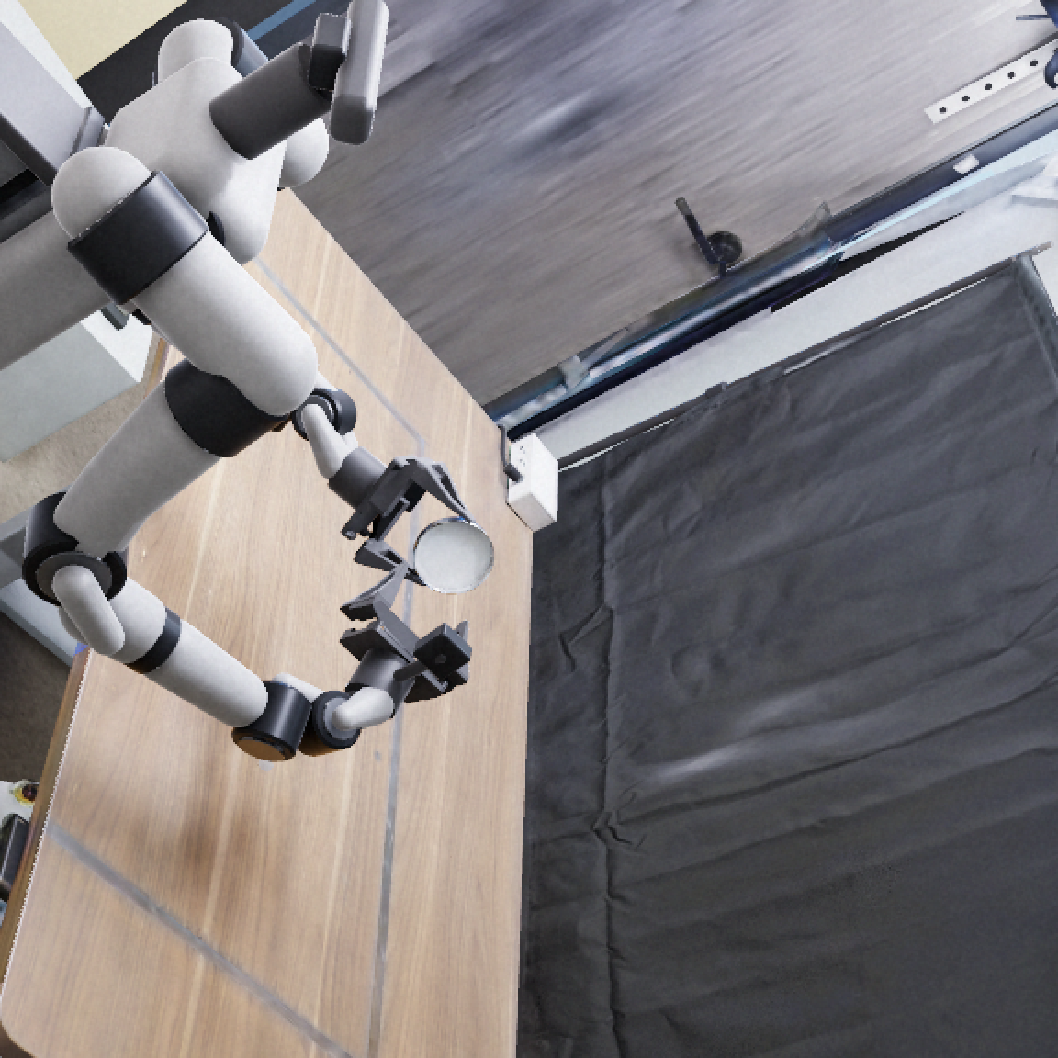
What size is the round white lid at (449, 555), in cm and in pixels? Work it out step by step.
Real size ≈ 8.5 cm
Edge pixels: (413, 555), (493, 555)
Apparent size = 493 - 413 = 80 px
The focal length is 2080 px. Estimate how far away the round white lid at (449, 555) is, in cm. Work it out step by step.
Distance from the camera = focal length * real size / apparent size = 2080 * 8.5 / 80 = 221.0 cm
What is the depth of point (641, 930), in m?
2.58
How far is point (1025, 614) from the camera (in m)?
2.63
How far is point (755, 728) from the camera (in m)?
2.77
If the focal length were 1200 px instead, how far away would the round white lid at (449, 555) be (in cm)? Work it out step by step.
Distance from the camera = focal length * real size / apparent size = 1200 * 8.5 / 80 = 127.5 cm
